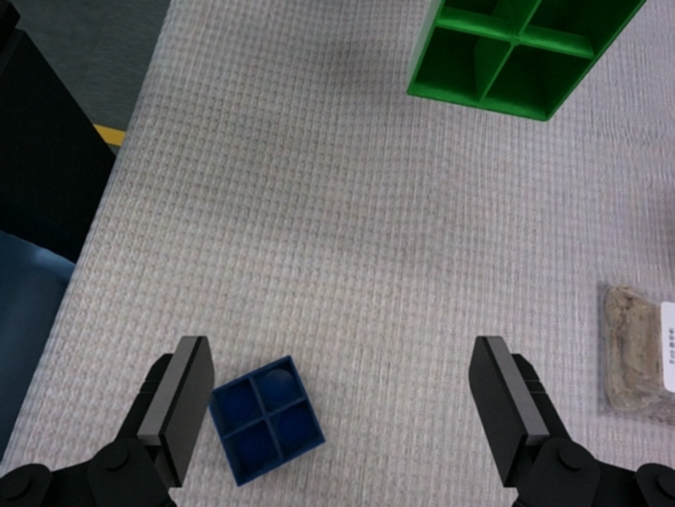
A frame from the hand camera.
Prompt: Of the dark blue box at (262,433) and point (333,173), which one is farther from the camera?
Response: Point (333,173)

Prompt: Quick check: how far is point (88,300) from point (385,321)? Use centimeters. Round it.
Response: Approximately 25 centimeters

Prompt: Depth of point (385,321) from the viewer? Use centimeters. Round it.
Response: Approximately 38 centimeters

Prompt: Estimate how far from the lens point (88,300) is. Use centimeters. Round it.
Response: Approximately 35 centimeters

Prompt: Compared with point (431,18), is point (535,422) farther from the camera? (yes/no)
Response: No

